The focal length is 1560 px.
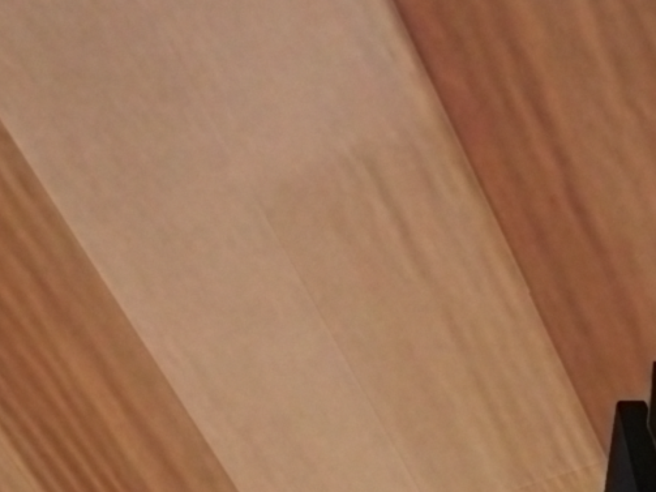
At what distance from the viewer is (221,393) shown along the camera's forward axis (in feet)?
0.840

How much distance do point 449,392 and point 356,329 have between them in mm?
20

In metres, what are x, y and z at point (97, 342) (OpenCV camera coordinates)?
(-0.037, 0.015, 0.250)

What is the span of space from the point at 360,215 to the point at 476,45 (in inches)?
1.31

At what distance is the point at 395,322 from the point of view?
24.8 cm

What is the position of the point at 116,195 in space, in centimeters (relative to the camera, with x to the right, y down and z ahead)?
(-3.2, -0.8, 23.4)

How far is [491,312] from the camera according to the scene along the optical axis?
0.247 m

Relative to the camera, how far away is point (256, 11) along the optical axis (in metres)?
0.217

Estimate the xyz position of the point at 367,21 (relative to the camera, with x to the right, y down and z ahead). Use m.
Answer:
(0.006, -0.032, 0.218)

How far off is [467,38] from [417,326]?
0.051 m

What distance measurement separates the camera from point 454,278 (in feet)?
0.798

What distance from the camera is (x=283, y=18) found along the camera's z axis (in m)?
0.218

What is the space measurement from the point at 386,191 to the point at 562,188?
26 millimetres

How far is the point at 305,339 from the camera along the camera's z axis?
0.250 metres

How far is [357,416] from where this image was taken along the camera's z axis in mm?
259

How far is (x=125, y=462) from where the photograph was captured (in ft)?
0.868
